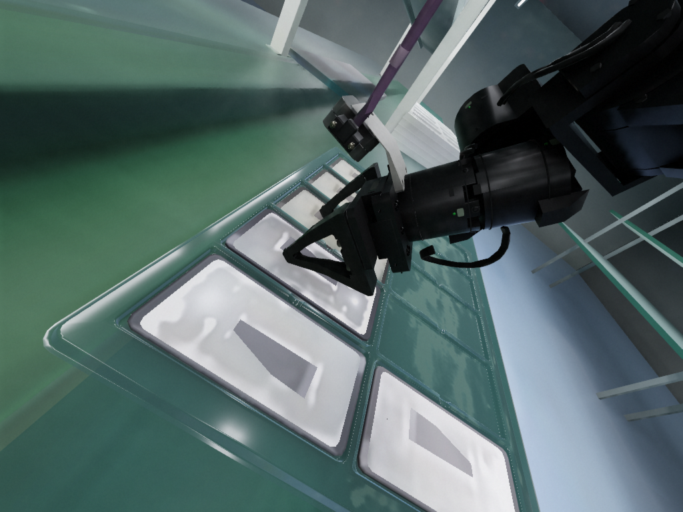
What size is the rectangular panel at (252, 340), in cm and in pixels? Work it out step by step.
True size ≈ 17.3 cm
Endpoints: (166, 287), (356, 405)
Size in the image = √((356 - 166)² + (405 - 287)²) = 224 px
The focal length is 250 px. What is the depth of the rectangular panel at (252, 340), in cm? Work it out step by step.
Depth = focal length · true size / size in the image = 250 · 17.3 / 224 = 19.3 cm
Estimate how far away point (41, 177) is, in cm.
19.6
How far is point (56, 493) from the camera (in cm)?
11.3
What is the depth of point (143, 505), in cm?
12.4
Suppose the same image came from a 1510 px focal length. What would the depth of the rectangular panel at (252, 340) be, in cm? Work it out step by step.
Depth = focal length · true size / size in the image = 1510 · 17.3 / 224 = 116.6 cm
